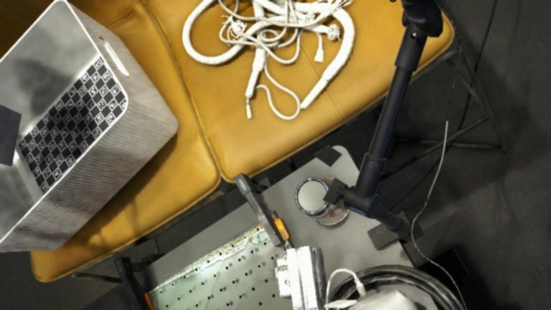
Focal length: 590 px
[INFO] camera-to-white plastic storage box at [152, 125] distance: 1012 mm
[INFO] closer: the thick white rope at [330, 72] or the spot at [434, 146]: the thick white rope at [330, 72]
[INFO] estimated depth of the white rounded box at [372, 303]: 757 mm
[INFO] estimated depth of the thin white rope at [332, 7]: 996 mm
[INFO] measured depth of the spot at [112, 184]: 1072 mm
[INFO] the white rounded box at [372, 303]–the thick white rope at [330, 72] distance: 403 mm
